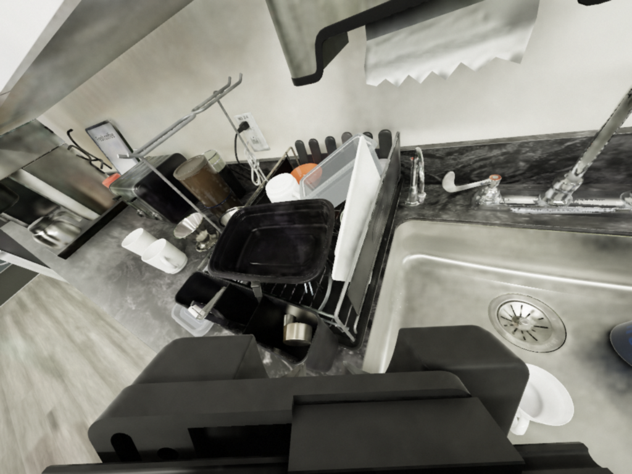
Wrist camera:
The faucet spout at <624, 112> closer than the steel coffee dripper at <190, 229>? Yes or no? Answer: Yes.
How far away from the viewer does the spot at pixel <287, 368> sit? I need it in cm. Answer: 37
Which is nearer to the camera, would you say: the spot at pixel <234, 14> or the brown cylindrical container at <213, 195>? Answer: spot at pixel <234, 14>
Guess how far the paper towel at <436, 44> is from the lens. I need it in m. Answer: 0.23
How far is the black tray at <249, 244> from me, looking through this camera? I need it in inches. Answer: 16
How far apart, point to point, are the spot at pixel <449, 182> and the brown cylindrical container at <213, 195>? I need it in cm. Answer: 61
